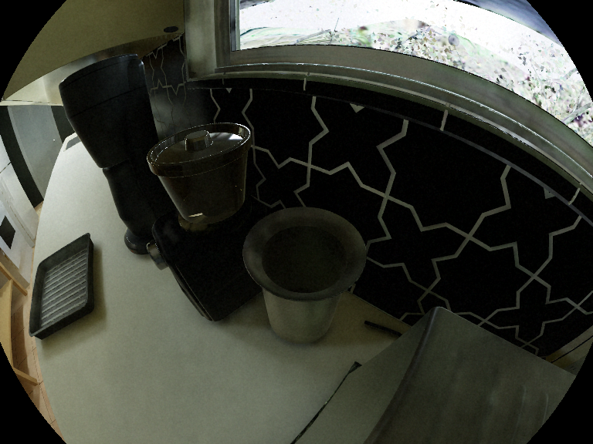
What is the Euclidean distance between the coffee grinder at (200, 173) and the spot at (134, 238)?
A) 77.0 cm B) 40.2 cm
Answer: B
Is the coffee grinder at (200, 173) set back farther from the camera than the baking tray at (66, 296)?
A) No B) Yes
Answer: A
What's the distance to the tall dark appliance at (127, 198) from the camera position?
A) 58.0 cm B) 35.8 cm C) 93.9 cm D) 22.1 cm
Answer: B
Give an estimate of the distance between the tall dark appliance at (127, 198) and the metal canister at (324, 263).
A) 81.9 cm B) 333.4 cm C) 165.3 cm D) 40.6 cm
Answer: D
